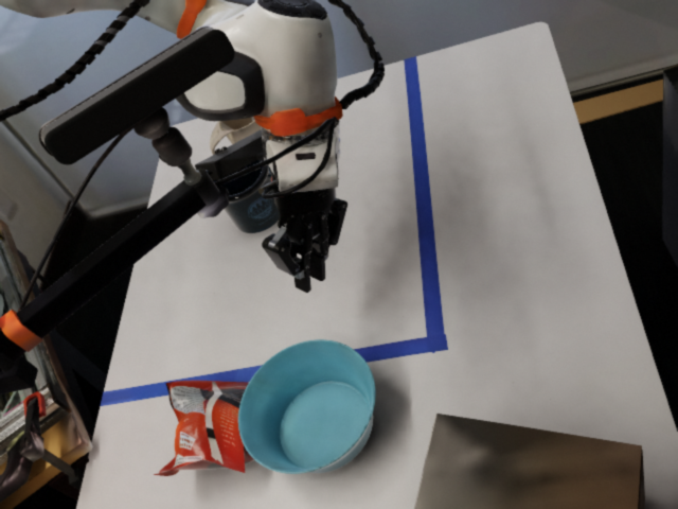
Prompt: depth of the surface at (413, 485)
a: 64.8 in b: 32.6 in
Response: b: 32.6 in

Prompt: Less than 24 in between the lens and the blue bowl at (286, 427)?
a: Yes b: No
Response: b: No

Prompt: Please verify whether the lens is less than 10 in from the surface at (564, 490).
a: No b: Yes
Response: a: No

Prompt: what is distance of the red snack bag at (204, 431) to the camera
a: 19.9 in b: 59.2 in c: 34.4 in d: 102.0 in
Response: c: 34.4 in

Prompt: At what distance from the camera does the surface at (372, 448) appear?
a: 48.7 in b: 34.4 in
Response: b: 34.4 in

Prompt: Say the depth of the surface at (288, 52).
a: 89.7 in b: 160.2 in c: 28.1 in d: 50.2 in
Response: c: 28.1 in

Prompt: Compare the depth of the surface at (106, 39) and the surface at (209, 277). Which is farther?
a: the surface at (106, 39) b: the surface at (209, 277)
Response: b: the surface at (209, 277)

